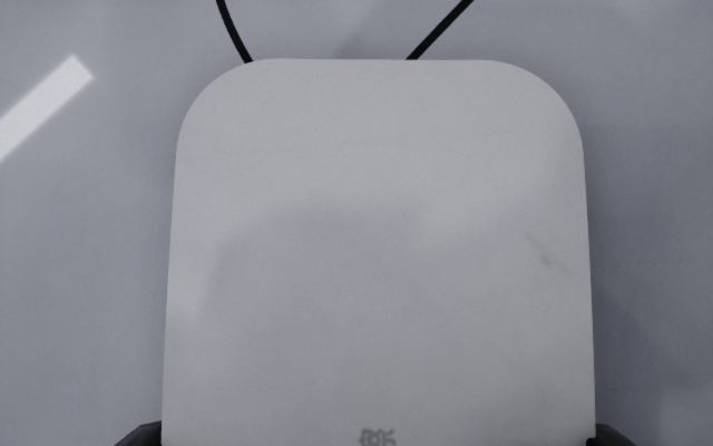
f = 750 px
Where along the depth axis is the point at x=355, y=46, counting from the camera, in cm? -> 16.1cm
Looking at this photo, what's the depth of the point at x=650, y=155, in cm? -> 15.8cm
What is the direct line distance between the point at x=312, y=328 and the point at x=420, y=108, in cm? -> 3.6cm
Compute the depth of the point at x=443, y=77 in camera coordinates. (in cm) -> 11.2cm
Which of the point at x=31, y=254 and the point at x=420, y=108 is at the greater distance from the camera? -> The point at x=31, y=254
How far away does the point at x=312, y=328 sit from the point where this was shot, in cm? -> 10.2cm
